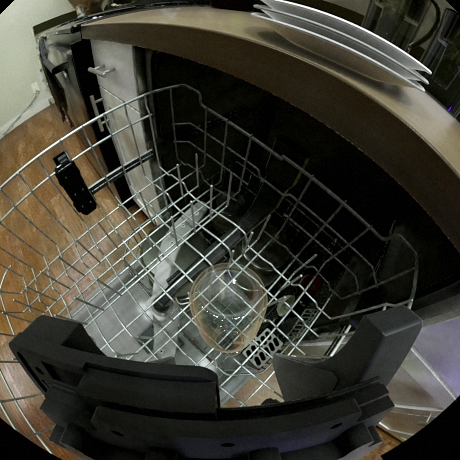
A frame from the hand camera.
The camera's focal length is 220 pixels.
The spot at pixel (381, 155) lies ahead of the gripper tips, along the gripper axis, by 0.02 metres.
In the wrist camera image, the vertical offset of the clear glass container at (220, 296) from the gripper's pointing line is 0.02 metres up.
To be level with the clear glass container at (220, 296), the gripper must still advance 0.06 metres.
Along where the gripper points, the separation between its tips and the dishwasher rack at (280, 170) is 0.24 metres.
Compared with the jaws, the white plate at (295, 35) is off to the right.
In the pointing direction, the distance still to close between the jaws and the white plate at (295, 35) is 0.05 metres.
Measured in the wrist cam image, the white plate at (295, 35)'s vertical distance from the end effector's aim line is 0.25 metres up.
